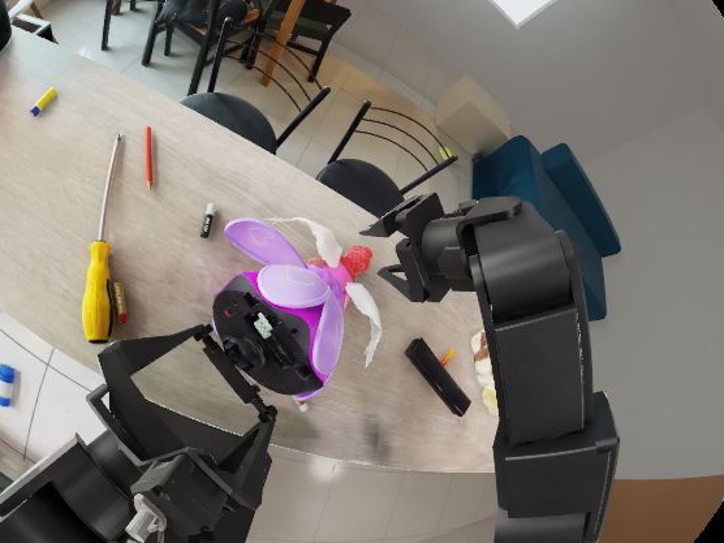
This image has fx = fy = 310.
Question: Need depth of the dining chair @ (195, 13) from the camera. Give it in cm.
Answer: 89.0

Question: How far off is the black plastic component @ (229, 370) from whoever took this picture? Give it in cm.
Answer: 21.5

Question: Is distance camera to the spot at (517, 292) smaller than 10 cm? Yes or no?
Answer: no

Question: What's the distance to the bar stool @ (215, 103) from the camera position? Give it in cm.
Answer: 68.0

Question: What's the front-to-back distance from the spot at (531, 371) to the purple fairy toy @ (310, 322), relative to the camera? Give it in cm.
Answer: 5.3

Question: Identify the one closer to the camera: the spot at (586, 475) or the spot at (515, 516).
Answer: spot at (586, 475)

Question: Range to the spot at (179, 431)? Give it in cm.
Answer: 84.7

